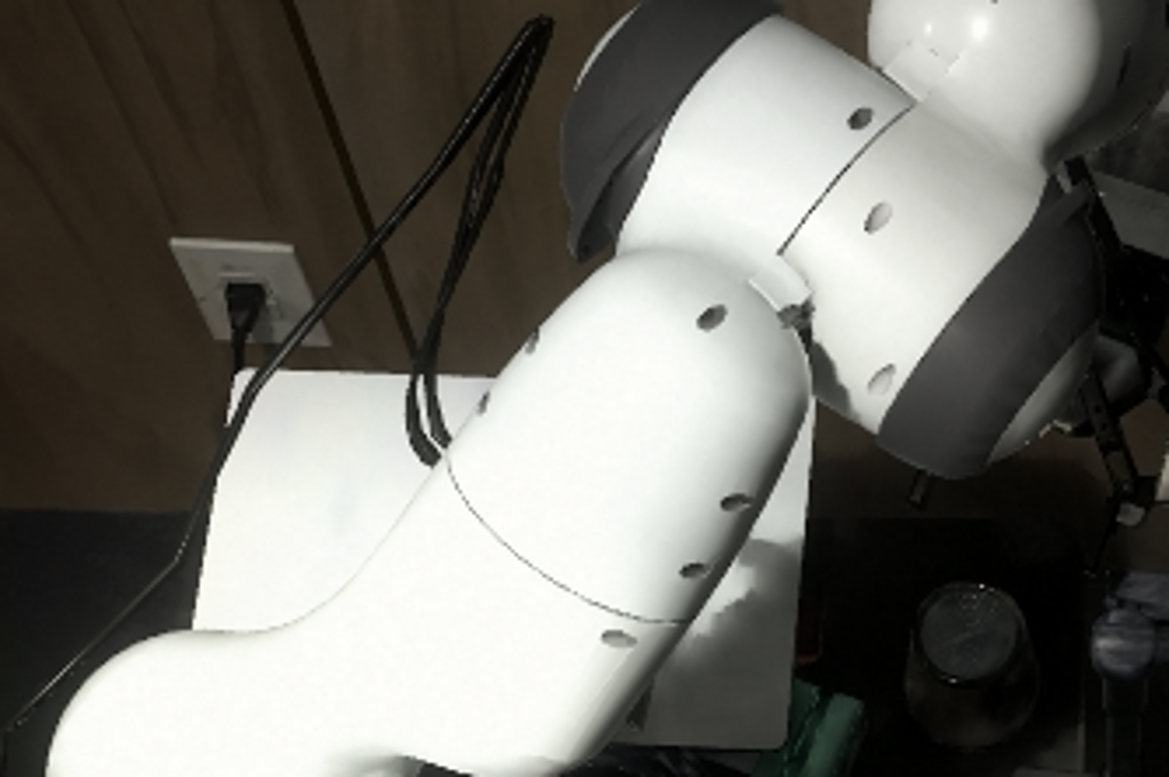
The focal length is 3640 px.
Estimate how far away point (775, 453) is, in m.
1.28
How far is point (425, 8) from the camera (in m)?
2.10
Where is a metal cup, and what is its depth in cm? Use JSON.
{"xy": [988, 663], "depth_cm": 176.8}
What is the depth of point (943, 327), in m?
1.30
